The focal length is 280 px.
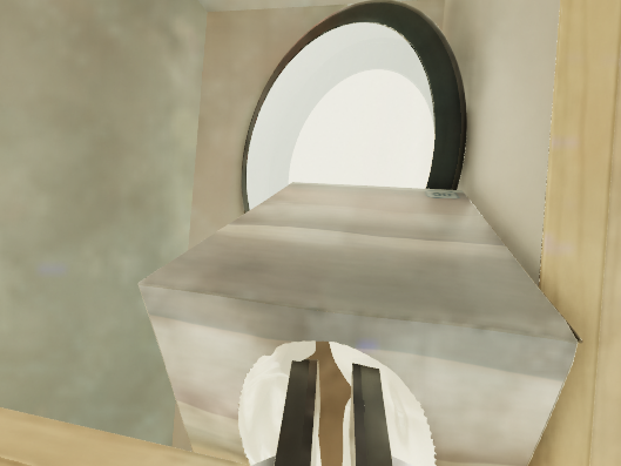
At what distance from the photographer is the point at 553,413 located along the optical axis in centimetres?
7.7

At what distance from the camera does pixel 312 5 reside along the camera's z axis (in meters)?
0.386

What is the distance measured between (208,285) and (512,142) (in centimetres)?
12.4

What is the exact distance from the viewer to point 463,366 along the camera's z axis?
0.066 meters

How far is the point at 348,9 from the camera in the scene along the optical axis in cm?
26.7

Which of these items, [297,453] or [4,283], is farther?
[4,283]

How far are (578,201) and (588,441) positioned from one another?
71mm

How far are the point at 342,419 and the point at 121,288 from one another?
287 mm

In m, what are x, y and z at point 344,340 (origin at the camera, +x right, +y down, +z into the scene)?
(0.010, 0.028, 0.072)

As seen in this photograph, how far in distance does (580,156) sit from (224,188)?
39.9 cm

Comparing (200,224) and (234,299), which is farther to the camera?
(200,224)

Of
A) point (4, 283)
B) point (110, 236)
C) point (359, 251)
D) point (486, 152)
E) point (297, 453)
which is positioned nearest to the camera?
point (297, 453)

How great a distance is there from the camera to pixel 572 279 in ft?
0.250

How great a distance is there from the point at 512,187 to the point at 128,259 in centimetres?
37.1

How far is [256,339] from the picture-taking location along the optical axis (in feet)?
0.266

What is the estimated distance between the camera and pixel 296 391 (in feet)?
0.234

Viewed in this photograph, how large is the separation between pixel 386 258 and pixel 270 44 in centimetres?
42.1

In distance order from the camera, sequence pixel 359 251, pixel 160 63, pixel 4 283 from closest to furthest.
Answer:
pixel 359 251
pixel 4 283
pixel 160 63

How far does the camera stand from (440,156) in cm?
18.8

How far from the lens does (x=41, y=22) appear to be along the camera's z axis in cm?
25.1

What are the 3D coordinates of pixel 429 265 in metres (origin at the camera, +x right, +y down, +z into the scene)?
(0.038, 0.010, 0.086)

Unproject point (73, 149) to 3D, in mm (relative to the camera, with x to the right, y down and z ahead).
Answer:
(-208, -75, 280)

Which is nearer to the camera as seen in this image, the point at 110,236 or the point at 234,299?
the point at 234,299
